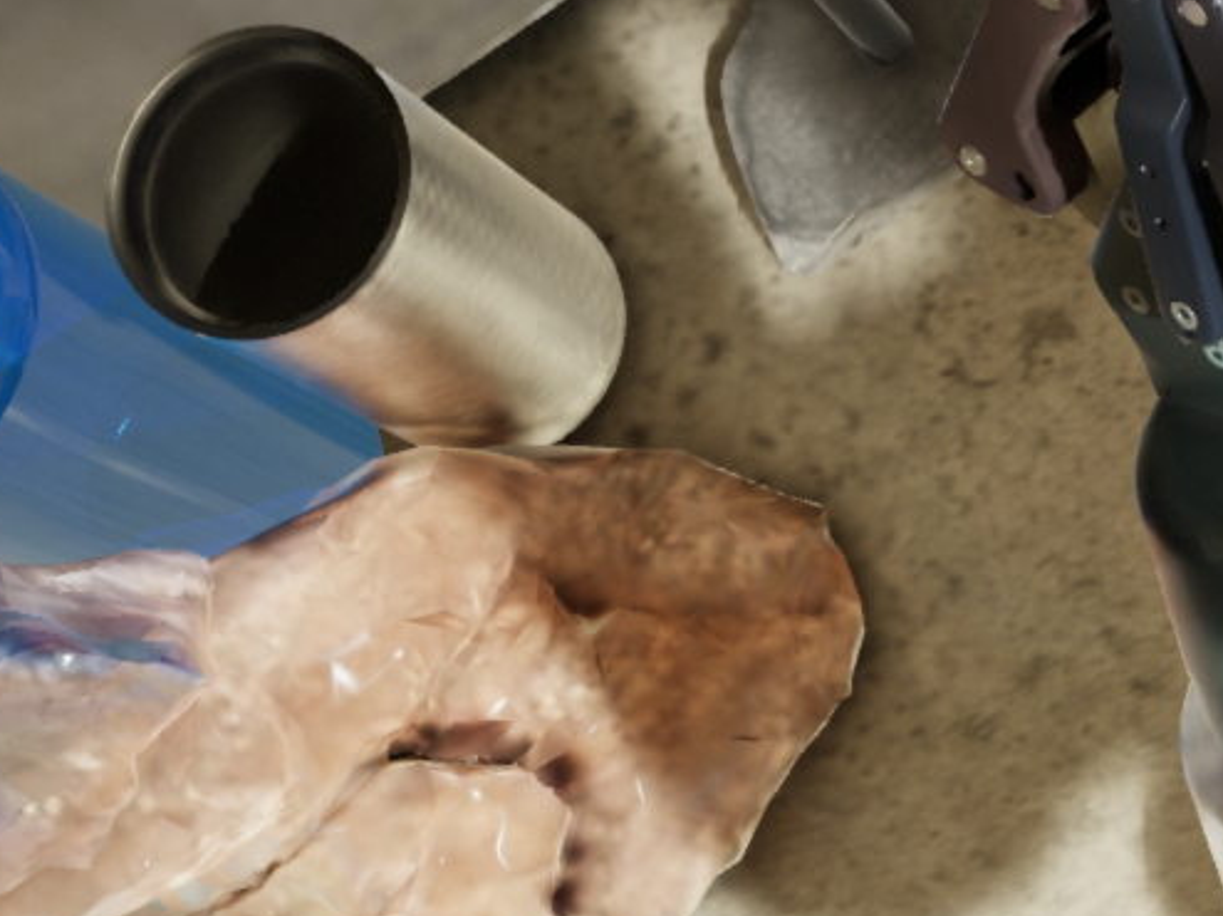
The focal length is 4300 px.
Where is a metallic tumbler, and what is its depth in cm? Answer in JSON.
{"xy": [263, 209], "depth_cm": 112.9}
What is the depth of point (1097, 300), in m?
1.173
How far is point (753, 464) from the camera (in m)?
1.191
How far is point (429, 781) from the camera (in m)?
1.118
